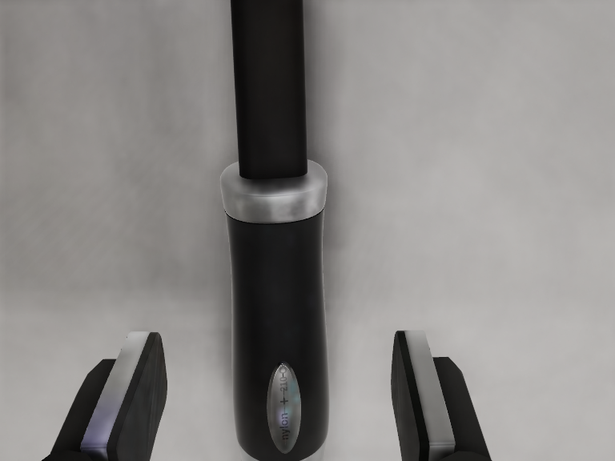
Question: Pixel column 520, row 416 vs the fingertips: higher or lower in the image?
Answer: Lower.

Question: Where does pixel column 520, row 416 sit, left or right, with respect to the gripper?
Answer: right

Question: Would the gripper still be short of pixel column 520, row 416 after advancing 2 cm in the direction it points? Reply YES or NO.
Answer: YES.

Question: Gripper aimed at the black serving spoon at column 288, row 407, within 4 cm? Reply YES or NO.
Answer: YES.

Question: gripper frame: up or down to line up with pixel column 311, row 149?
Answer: up

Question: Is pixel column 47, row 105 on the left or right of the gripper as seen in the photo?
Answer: left

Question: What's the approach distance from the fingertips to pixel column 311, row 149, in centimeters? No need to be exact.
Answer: 3

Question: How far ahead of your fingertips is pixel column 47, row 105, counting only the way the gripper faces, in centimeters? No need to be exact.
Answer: 3

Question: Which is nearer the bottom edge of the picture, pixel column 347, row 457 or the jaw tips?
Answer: Pixel column 347, row 457.

